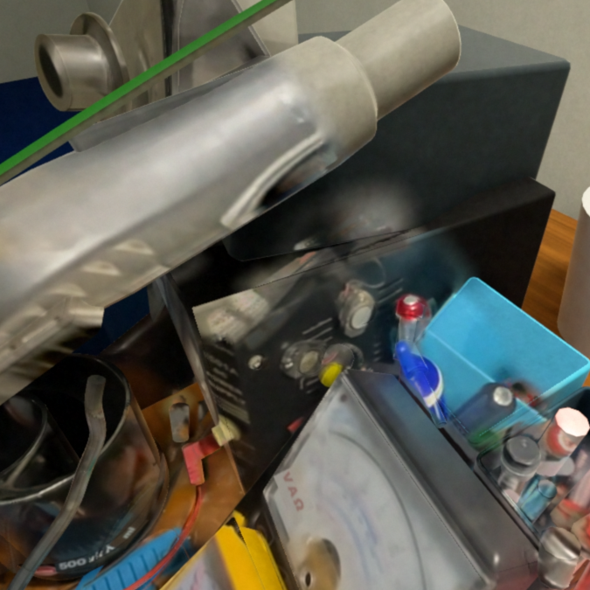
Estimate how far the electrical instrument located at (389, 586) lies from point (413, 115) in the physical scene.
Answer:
165 mm
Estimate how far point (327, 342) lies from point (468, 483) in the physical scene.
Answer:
90 mm
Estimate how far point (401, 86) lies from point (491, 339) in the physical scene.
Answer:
134 mm
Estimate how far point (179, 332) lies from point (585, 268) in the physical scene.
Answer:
269 mm
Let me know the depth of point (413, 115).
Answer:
190 mm
